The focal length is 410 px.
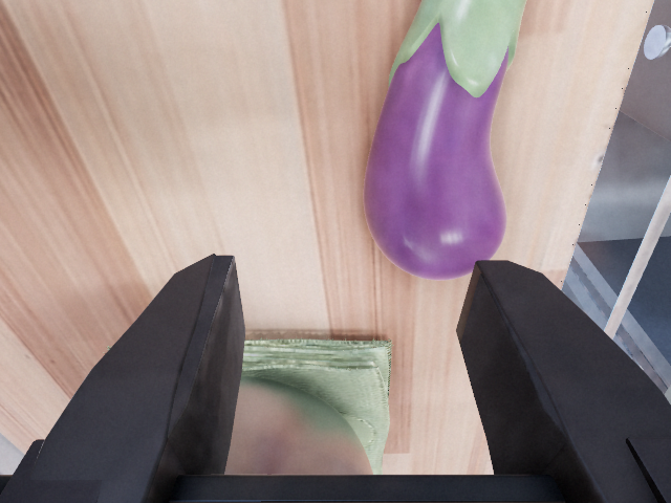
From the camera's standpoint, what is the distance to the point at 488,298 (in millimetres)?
73

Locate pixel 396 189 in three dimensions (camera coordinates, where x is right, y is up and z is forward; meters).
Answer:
(0.015, 0.015, 0.096)

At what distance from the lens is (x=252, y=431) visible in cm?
12.1

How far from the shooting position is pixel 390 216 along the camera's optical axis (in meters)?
0.101

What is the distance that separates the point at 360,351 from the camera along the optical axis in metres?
0.146

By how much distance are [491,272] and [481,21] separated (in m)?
0.048

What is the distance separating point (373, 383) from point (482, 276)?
85mm

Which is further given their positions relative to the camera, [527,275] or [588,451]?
[527,275]

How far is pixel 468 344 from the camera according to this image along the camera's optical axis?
3.28 inches

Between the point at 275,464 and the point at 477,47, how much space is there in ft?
0.380

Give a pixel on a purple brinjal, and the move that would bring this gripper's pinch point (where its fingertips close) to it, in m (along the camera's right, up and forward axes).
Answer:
(448,222), offset (0.023, 0.018, 0.011)

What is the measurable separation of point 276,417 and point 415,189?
3.30 inches

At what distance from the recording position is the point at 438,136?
0.288 ft

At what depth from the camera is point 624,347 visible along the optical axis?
350 millimetres

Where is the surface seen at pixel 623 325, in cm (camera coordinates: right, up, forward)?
(26.3, -6.8, 37.0)

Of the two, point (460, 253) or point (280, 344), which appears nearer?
point (460, 253)

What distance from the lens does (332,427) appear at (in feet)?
0.455
